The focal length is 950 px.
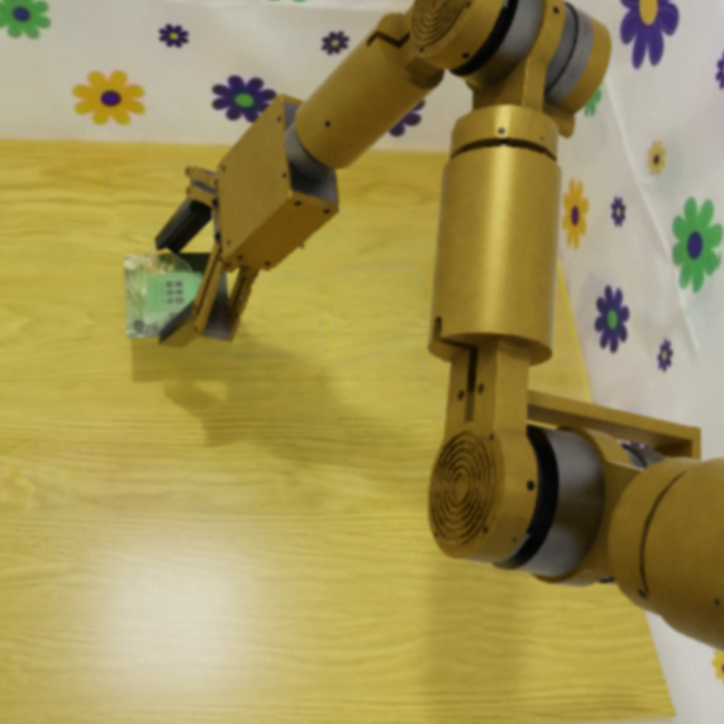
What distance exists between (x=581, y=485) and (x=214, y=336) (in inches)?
13.65

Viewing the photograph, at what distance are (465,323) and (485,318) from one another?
10mm

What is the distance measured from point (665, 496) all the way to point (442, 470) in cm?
13.4

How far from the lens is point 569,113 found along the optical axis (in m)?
0.578

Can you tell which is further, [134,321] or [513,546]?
[134,321]

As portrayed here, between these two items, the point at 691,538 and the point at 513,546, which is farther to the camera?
the point at 513,546

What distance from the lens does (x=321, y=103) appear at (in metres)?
0.599

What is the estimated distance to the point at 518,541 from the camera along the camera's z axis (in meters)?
0.469

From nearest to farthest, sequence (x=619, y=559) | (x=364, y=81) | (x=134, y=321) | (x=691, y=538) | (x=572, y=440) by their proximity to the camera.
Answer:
(x=691, y=538), (x=619, y=559), (x=572, y=440), (x=364, y=81), (x=134, y=321)

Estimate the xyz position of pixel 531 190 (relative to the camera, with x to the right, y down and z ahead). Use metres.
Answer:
(0.088, -0.089, 0.507)

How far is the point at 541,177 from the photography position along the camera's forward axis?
512mm

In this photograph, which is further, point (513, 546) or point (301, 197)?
point (301, 197)

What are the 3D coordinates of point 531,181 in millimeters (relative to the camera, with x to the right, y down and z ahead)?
(88, -94, 508)

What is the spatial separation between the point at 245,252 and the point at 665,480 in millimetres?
365

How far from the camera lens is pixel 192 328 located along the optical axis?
2.498 ft

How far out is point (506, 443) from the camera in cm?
47.0

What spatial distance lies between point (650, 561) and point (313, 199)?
34.1 cm

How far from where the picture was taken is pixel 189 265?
0.830 m

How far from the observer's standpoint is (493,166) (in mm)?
509

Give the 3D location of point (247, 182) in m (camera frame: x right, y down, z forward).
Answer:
(-0.081, -0.126, 0.677)

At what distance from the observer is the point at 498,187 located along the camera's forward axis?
1.657 ft

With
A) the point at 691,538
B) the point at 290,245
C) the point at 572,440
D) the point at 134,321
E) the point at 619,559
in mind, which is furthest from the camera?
the point at 134,321

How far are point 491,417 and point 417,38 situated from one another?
222mm
